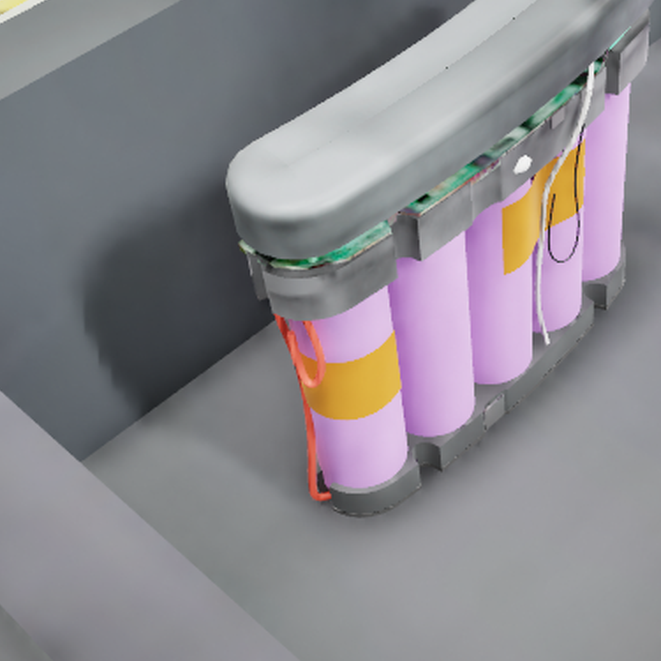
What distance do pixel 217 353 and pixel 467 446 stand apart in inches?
2.95

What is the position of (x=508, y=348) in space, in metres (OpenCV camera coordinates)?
(0.043, 0.004, 0.293)

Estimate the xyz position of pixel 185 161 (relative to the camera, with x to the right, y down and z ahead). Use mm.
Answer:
(-34, -40, 290)

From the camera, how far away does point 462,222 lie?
9.87 inches

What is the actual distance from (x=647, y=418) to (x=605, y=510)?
1.20 inches

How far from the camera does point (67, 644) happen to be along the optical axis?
15.9cm

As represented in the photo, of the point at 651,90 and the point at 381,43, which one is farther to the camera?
the point at 651,90

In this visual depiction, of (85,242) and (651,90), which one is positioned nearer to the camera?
(85,242)

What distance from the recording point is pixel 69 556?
0.552 feet

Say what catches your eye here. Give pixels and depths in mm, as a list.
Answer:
- grey plastic cover (505, 30): 251 mm

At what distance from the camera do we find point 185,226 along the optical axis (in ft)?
0.985

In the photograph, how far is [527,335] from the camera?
0.972 ft

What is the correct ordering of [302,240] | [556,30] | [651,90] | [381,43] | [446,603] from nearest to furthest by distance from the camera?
[302,240] → [556,30] → [446,603] → [381,43] → [651,90]

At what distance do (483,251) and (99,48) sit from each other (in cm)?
9.2

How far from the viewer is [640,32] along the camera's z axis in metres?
0.277

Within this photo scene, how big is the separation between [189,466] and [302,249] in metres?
0.100

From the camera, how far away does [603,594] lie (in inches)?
10.45

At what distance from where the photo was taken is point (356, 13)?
0.307 meters
